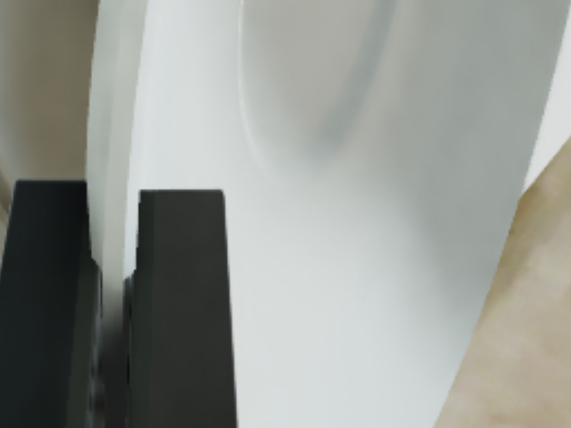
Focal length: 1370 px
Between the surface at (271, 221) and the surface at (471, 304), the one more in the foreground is the surface at (271, 221).
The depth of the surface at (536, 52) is 8.5 inches.
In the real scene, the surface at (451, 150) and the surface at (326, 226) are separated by 1.5 inches, point to point.
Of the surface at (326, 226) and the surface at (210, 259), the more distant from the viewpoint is the surface at (326, 226).
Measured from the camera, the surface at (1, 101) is 6.6 inches away.
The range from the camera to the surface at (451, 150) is 8.1 inches.
